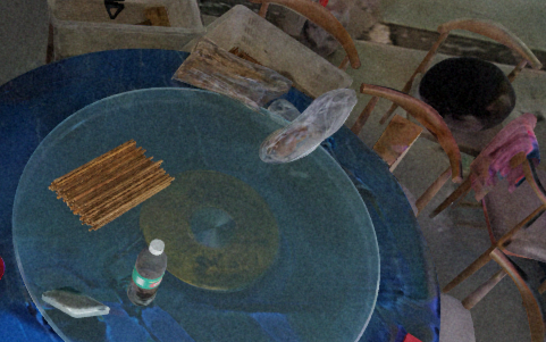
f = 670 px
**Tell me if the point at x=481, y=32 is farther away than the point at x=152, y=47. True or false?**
True.

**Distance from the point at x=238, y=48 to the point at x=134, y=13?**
Approximately 0.43 meters.

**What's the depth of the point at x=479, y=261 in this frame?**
Approximately 2.68 meters.

